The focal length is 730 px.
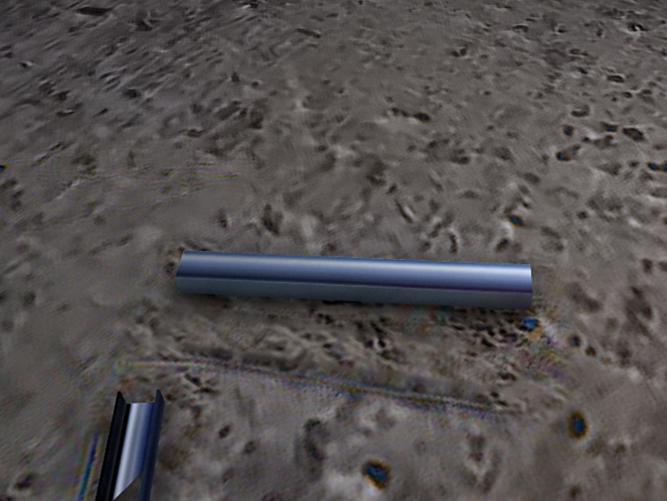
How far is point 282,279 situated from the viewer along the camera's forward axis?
24.7 centimetres

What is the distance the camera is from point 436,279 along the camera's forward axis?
24.2cm

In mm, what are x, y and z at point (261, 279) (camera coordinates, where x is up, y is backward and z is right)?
(-10, -247, -24)

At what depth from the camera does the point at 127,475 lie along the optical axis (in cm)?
21.2

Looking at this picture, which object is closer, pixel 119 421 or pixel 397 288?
pixel 119 421

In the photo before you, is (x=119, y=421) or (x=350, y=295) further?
(x=350, y=295)

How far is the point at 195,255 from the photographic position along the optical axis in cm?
25.7

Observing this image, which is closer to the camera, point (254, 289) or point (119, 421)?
point (119, 421)

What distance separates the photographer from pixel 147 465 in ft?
0.676

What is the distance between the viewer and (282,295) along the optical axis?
251mm

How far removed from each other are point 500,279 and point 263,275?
0.259ft

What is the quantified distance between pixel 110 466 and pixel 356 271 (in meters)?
0.098

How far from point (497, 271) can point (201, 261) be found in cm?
10.1

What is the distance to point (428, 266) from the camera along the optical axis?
0.246 m

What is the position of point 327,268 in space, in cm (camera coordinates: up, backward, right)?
(-0.6, -24.9, -0.2)

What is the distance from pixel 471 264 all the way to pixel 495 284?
11mm

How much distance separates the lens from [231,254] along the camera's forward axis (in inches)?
10.07
